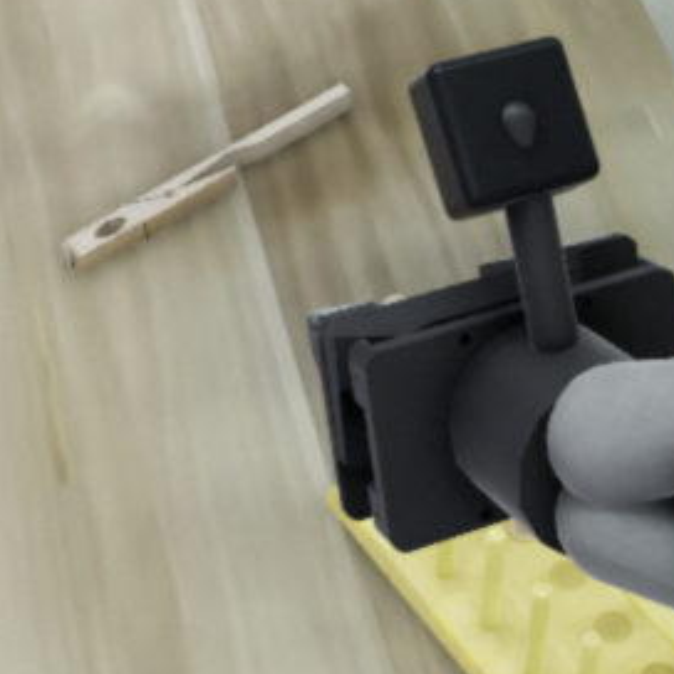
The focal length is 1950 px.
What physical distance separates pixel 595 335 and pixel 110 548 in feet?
1.25

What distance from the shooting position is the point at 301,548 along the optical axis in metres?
0.88

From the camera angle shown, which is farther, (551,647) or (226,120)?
(226,120)

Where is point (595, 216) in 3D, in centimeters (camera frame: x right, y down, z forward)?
(13.4, -6.2, 100.5)

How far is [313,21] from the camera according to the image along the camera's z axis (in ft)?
3.65

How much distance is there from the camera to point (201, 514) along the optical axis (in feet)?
2.93

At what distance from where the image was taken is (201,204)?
101.7cm

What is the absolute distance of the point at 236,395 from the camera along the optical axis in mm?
937

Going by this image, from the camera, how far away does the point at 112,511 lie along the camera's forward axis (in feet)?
2.94

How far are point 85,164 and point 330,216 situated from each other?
13.6 centimetres

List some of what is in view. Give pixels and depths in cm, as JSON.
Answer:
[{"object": "wooden test tube holder", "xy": [132, 226], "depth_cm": 99.2}]

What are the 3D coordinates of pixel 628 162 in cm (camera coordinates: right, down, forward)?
(15.5, -9.3, 103.0)

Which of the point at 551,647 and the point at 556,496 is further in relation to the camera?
the point at 551,647

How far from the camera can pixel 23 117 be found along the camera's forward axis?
106.6 cm

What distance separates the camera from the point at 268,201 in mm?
1020

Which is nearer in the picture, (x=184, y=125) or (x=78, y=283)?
(x=78, y=283)

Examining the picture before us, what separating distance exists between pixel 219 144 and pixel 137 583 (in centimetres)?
27.7
